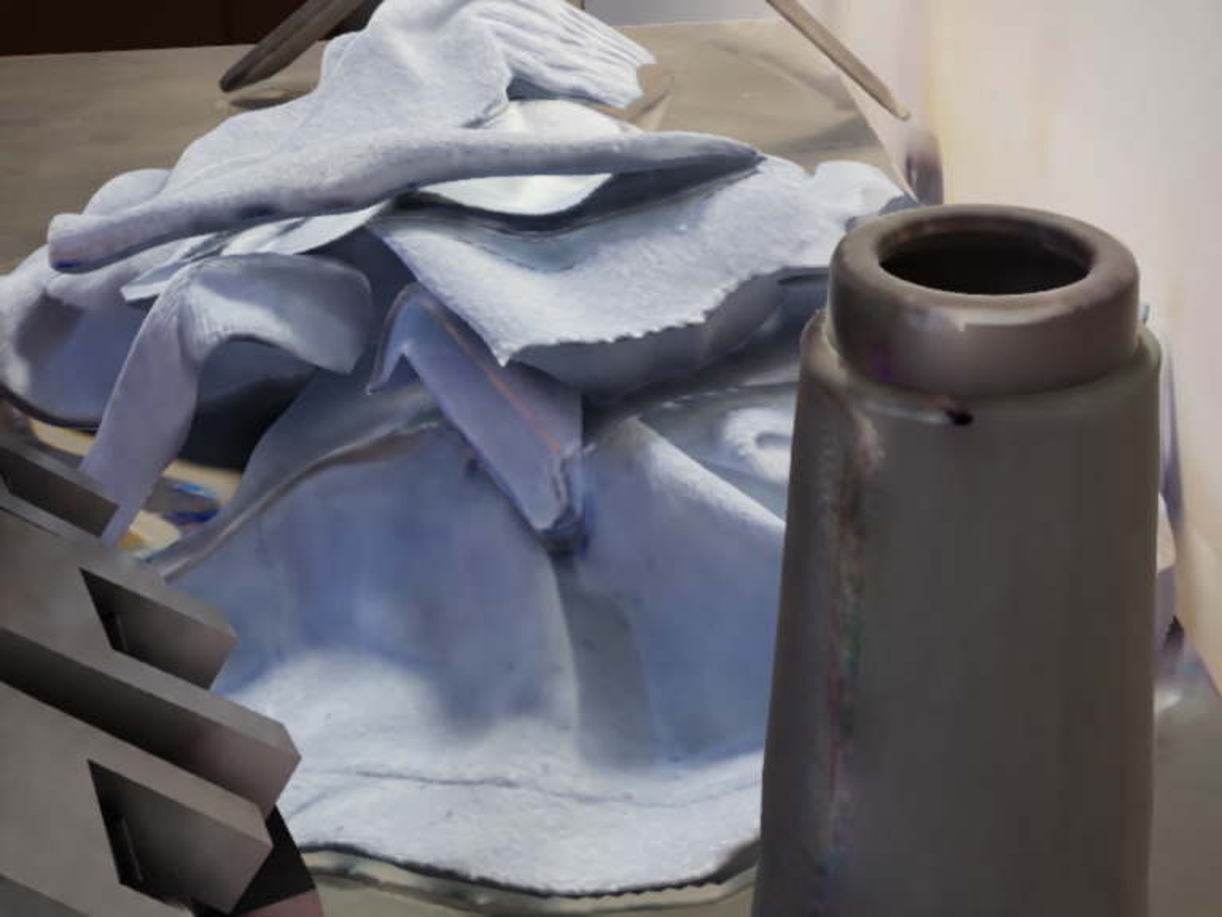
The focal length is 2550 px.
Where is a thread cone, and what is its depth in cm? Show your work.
Pixel: (1036, 551)
Endpoints: (782, 558), (1156, 565)
Size in the image = √((1156 - 782)² + (565 - 558)²) = 374 px
Physical size ≈ 4.3 cm
Depth = focal length × physical size / size in the image = 2550 × 4.3 / 374 = 29.3 cm
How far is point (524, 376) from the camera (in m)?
0.44
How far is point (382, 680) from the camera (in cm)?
43.2
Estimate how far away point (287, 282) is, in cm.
44.6
